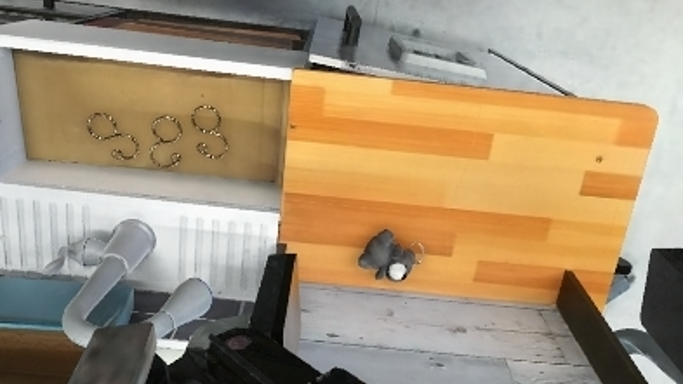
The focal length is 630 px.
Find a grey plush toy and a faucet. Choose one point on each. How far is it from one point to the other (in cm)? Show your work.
Grey plush toy: pixel (390, 252), depth ≈ 70.7 cm
Faucet: pixel (122, 245), depth ≈ 66.7 cm
Gap in the image plane ≈ 28.7 cm
Depth gap = 70.7 − 66.7 = 4.0 cm
Distance = √(gap in the image plane² + depth gap²) = √(28.7² + 4.0²) = 29.0 cm
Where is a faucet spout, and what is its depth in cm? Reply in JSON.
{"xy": [79, 325], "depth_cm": 53.0}
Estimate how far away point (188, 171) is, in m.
0.804
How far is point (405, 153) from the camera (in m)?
0.688
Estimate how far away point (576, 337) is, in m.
0.694
